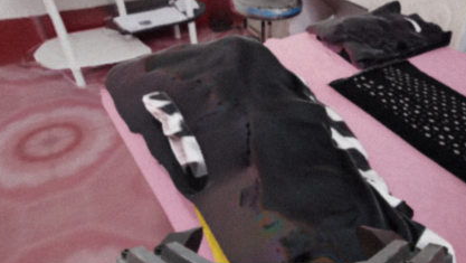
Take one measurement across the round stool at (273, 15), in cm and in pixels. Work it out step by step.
True size ≈ 26.2 cm
Edge pixels: (238, 15), (298, 15)
Size in the image = 298 - 238 = 60 px
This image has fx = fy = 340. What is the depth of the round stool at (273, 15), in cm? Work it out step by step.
Distance from the camera = focal length * true size / size in the image = 340 * 26.2 / 60 = 148.5 cm
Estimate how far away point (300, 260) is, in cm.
29.1
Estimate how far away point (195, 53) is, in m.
0.58
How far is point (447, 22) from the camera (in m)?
0.99
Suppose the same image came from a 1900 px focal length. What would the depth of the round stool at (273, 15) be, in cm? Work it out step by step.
Distance from the camera = focal length * true size / size in the image = 1900 * 26.2 / 60 = 829.7 cm
